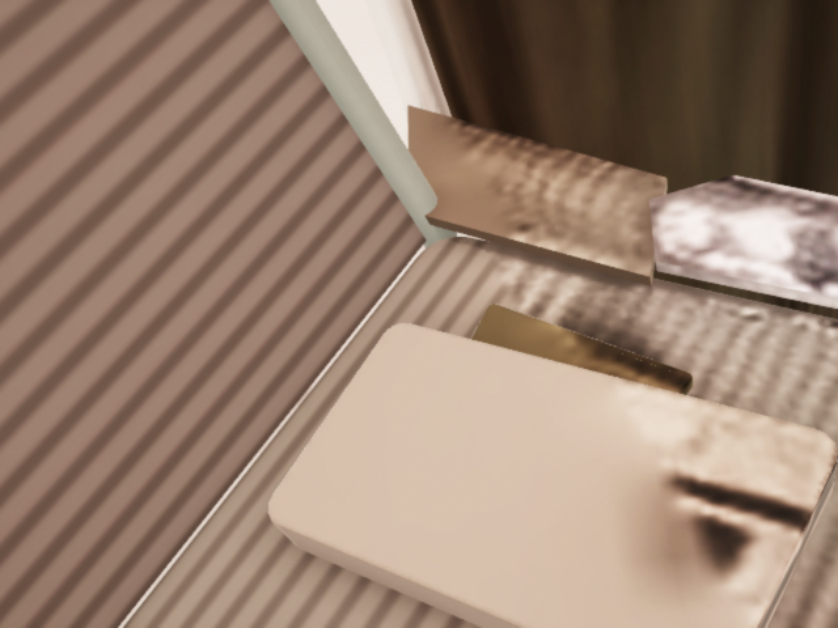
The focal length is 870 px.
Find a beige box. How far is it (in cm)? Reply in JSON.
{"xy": [487, 514], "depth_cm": 28.8}
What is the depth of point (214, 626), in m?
0.321
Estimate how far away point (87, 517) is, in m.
0.314
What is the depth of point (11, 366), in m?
0.285
